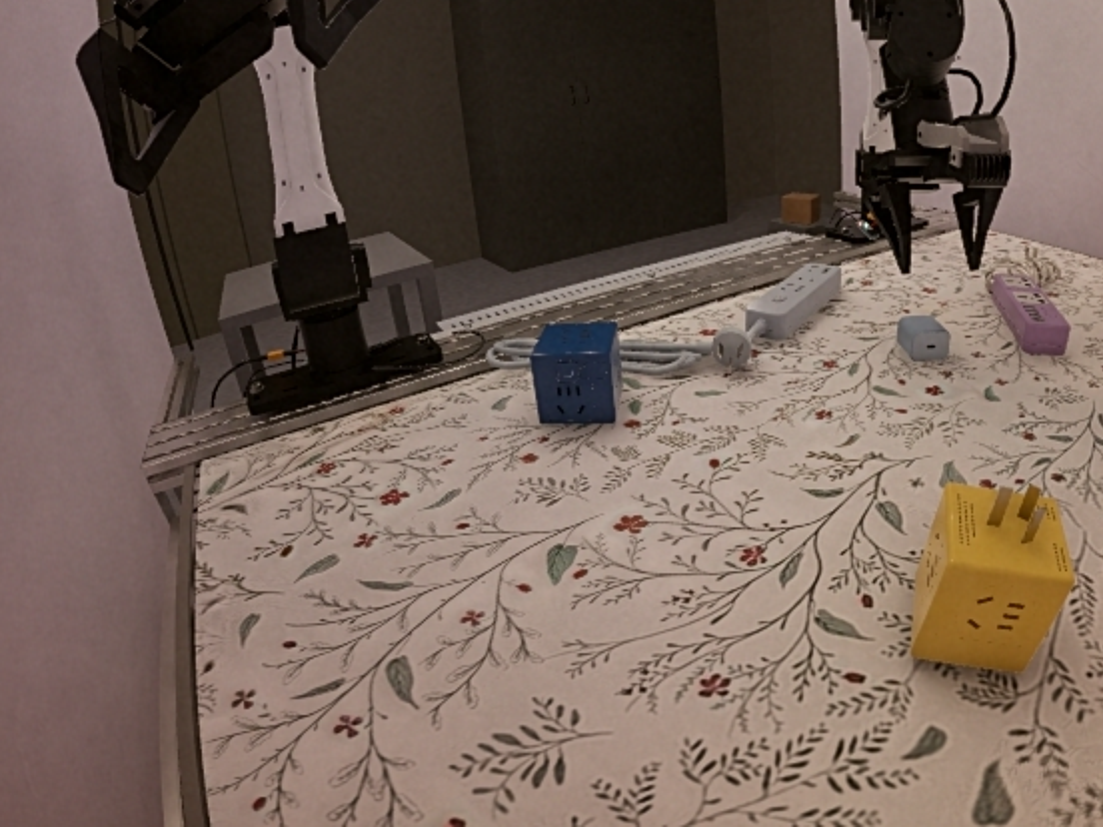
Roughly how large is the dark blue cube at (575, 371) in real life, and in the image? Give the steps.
Real size ≈ 7.8 cm
Edge pixels: (574, 323), (578, 423)
Size in pixels = sqrt((578 - 574)^2 + (423 - 323)^2) = 100 px
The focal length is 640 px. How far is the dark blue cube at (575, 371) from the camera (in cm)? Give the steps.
Depth = focal length * real size / size in pixels = 640 * 7.8 / 100 = 49.9 cm
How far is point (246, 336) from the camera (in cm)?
107.4
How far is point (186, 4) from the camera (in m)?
0.205
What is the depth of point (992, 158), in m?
0.375
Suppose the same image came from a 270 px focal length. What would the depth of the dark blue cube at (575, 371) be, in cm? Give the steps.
Depth = focal length * real size / size in pixels = 270 * 7.8 / 100 = 21.1 cm
